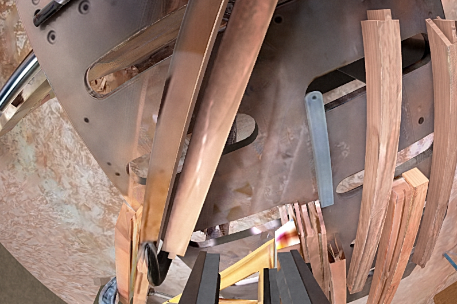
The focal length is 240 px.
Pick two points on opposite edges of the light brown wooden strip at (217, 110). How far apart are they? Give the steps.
Real size: about 3.6 cm
Edge pixels: (200, 104), (234, 117)
Size in the image = sqrt((234 - 200)^2 + (117 - 104)^2) = 36 px
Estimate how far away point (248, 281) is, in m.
0.407
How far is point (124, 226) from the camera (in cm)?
30.2
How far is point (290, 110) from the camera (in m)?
0.262
